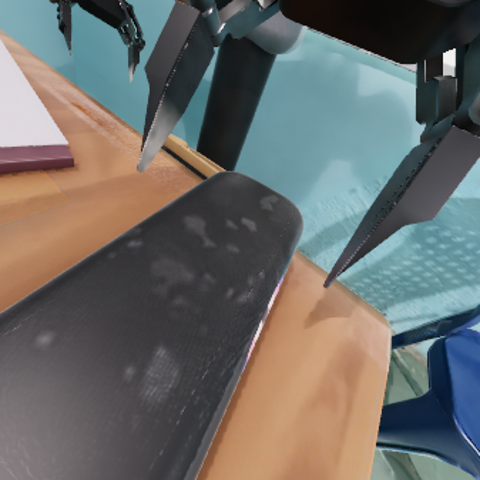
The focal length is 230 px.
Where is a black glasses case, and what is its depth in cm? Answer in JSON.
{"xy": [155, 319], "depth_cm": 6.3}
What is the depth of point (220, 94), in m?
0.532
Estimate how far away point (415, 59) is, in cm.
8.3
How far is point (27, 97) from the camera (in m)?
0.176
